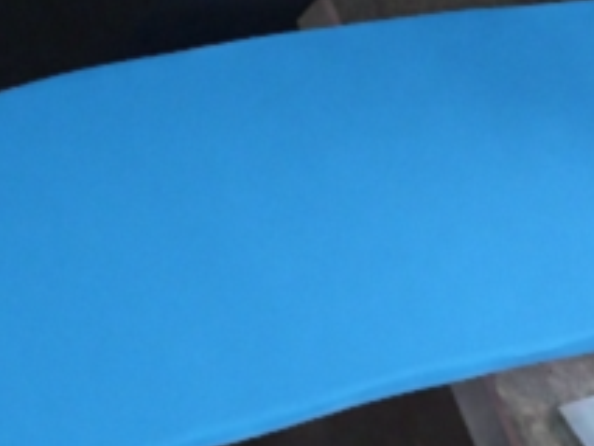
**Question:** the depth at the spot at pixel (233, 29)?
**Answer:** 6.0 ft

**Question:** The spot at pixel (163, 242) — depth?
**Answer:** 5.4 ft

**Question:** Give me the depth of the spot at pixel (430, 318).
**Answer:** 5.6 ft

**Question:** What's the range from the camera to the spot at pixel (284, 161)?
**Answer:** 5.6 ft

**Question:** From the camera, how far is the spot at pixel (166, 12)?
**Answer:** 5.9 ft

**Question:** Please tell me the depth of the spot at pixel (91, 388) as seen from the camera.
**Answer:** 5.2 ft

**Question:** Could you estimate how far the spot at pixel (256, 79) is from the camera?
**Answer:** 5.7 ft

